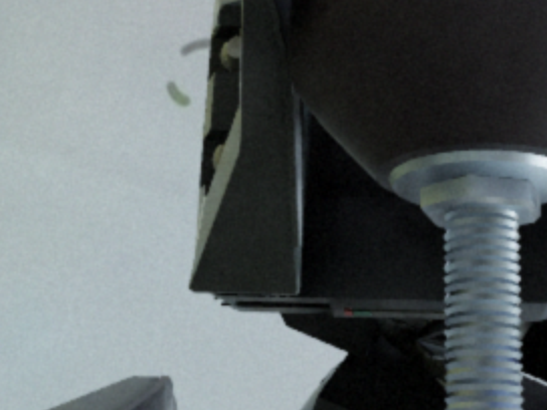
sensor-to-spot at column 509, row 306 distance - 6.1 inches
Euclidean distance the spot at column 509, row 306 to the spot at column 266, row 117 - 1.9 inches
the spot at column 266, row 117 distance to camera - 7.0 inches
